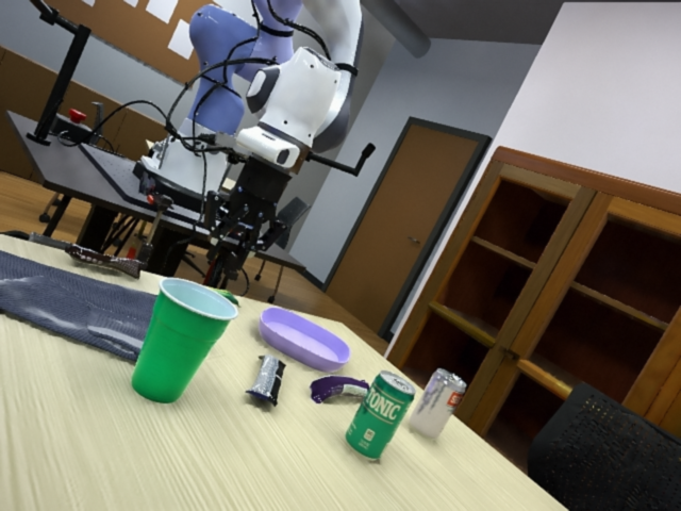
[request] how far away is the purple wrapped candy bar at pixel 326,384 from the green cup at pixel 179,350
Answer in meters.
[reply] 0.295 m
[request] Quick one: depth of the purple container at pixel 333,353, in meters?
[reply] 1.000 m
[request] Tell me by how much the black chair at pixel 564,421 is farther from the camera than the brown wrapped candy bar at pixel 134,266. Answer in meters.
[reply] 0.480 m
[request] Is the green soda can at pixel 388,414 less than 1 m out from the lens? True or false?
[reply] True
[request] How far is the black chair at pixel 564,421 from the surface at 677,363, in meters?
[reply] 0.345 m
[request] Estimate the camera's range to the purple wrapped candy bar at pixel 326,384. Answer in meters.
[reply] 0.765 m
